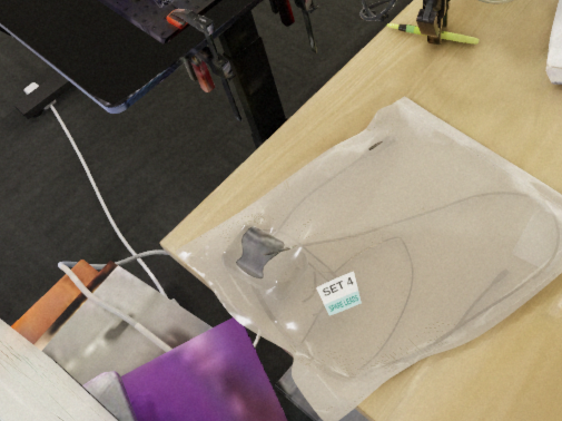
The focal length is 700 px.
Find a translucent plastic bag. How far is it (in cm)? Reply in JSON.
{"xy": [408, 189], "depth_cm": 98.2}
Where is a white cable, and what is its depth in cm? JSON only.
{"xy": [70, 273], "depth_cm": 111.2}
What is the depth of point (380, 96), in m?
1.11
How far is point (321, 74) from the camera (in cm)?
209.8
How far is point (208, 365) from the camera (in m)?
1.01
